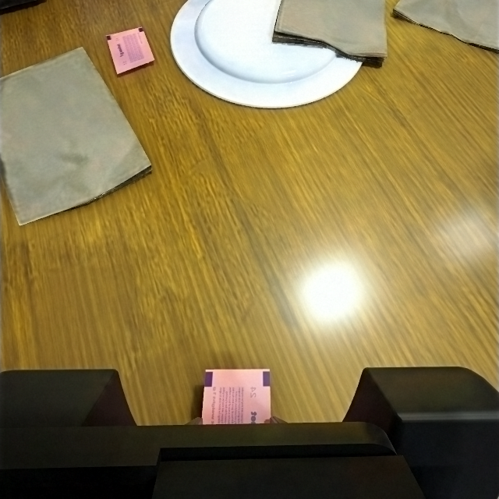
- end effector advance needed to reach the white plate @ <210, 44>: 0.213 m
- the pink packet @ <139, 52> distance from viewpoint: 0.279 m
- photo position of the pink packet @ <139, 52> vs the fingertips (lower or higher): higher
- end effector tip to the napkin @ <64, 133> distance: 0.252 m
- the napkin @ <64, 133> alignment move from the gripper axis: left: 0.138 m, up: 0.133 m
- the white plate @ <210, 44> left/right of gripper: left
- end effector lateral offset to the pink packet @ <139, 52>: left: 0.086 m
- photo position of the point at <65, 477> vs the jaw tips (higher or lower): lower
